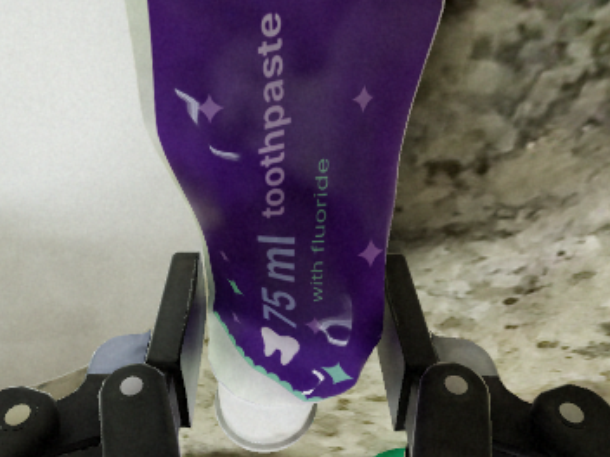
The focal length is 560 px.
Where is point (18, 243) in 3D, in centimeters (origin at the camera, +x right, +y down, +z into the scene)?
(-17.1, 0.9, 32.2)

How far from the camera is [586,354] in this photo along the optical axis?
19.2 centimetres

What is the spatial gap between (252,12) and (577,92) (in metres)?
0.07

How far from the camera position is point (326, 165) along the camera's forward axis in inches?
3.93

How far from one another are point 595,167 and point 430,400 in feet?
0.23

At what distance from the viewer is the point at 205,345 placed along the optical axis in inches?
7.17

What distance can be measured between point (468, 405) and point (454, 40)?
0.07 m

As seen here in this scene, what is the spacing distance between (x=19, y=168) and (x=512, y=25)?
0.951ft

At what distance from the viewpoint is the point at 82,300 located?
27.8cm

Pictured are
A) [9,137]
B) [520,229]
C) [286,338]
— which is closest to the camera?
[286,338]

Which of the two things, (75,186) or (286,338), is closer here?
(286,338)

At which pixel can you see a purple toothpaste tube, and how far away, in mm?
(266, 161), 97 mm

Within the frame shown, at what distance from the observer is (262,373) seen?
0.13 metres

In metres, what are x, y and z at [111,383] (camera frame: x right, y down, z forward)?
(-0.035, 0.028, 0.098)

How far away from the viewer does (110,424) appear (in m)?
0.09

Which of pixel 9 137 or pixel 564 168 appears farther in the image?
pixel 9 137

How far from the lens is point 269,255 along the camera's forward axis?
109mm

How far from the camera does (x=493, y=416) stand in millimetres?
103
